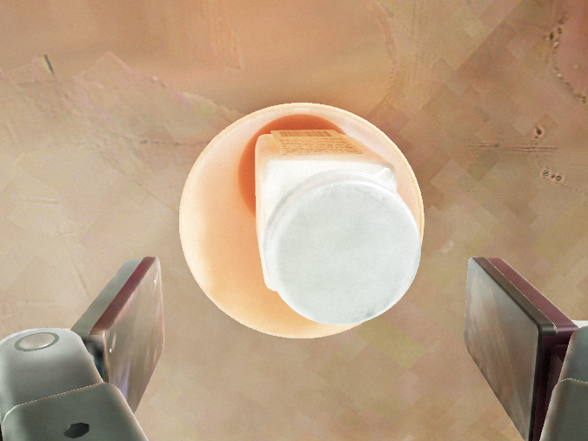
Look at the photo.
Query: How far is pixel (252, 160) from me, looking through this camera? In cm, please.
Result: 26.3 centimetres
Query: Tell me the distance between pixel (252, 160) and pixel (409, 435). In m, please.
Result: 0.162 metres
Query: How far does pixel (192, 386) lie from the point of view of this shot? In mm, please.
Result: 297 millimetres
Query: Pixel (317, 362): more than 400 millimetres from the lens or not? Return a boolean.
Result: false
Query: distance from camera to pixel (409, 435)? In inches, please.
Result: 12.0 inches
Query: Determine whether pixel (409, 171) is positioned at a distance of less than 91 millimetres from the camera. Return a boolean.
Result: false
